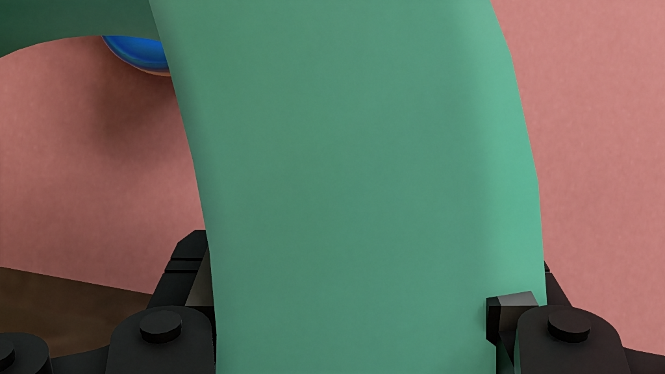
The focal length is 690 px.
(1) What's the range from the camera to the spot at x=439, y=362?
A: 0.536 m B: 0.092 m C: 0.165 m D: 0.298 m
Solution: B: 0.092 m
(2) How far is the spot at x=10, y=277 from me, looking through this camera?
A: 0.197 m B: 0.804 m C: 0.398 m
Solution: C: 0.398 m
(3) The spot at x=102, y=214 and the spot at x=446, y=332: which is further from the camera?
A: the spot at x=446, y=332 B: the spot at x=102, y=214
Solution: B: the spot at x=102, y=214
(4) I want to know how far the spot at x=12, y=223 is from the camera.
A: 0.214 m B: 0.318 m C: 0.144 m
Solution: B: 0.318 m
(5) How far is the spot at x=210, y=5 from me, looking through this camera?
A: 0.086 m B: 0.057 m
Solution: A: 0.086 m
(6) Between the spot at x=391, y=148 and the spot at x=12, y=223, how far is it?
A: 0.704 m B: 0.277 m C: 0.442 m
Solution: B: 0.277 m
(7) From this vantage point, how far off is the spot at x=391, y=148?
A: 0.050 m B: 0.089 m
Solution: B: 0.089 m
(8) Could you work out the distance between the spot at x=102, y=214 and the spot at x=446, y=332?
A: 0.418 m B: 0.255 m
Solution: B: 0.255 m
